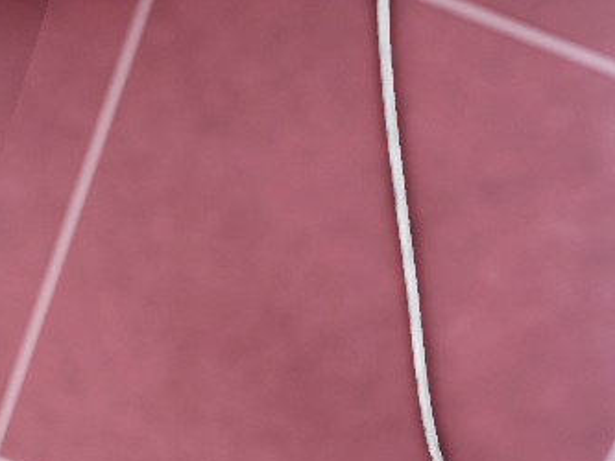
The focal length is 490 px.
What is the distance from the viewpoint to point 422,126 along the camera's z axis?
1.024 ft

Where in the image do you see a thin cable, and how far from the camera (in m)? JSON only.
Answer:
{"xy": [433, 441], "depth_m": 0.338}

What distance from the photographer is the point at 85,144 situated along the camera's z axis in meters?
0.31

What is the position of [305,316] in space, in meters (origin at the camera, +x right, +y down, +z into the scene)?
(-0.002, 0.057, 0.331)

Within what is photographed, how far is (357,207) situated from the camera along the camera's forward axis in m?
0.32

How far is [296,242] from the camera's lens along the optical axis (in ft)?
1.06

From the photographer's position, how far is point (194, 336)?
33.3 centimetres

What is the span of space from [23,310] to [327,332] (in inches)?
8.19

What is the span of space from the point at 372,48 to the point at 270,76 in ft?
0.22

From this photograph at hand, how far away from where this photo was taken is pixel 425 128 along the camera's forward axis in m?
0.31

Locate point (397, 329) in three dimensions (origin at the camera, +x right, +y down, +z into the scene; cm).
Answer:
(6.0, 6.6, 33.3)

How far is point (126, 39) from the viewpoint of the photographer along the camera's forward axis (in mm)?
302

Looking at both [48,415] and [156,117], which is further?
[48,415]

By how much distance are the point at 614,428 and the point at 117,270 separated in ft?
1.16

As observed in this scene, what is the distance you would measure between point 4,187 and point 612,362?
1.380ft

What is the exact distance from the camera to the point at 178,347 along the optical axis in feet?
1.10
